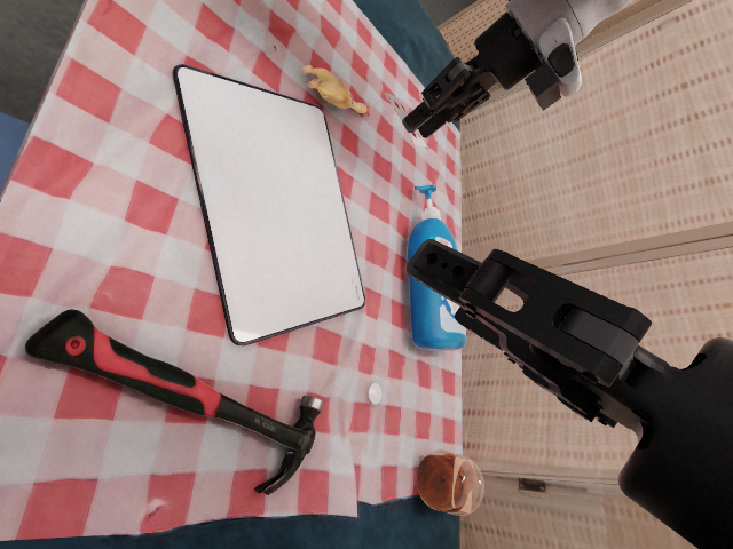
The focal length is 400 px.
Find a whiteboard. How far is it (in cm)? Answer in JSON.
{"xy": [272, 245], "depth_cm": 47.2}
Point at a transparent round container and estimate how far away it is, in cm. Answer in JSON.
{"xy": [439, 474], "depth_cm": 58.5}
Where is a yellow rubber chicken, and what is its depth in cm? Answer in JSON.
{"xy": [332, 87], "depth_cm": 57.3}
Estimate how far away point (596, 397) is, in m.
0.163
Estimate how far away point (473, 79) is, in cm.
48.3
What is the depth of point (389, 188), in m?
0.701
